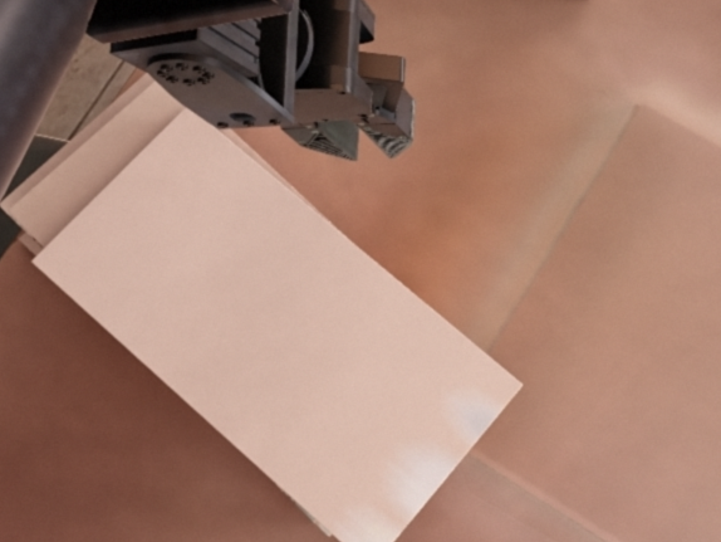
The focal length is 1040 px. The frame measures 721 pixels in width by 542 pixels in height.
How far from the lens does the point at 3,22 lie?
0.922 feet

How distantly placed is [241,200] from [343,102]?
7.85 inches

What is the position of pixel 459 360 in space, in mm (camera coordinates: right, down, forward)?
(64, 57, 665)

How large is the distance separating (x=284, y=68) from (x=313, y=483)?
0.928 feet

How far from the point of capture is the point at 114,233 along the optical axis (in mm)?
693

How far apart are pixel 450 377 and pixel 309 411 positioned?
92 millimetres

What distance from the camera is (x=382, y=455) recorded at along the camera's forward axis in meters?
0.650

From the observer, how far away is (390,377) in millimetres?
663

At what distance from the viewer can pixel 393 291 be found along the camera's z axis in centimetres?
67.8

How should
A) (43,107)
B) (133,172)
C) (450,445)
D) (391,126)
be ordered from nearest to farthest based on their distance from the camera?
(43,107), (391,126), (450,445), (133,172)

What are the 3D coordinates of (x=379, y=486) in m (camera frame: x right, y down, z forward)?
(0.012, 0.133, 0.645)

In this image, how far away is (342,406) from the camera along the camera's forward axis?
2.161 ft

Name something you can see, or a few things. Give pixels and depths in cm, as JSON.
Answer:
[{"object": "small panel", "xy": [362, 387], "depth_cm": 66.2}]

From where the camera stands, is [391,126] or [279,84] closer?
[279,84]

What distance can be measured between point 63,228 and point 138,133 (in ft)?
0.274

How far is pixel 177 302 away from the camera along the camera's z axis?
2.228 ft

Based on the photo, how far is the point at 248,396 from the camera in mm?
662
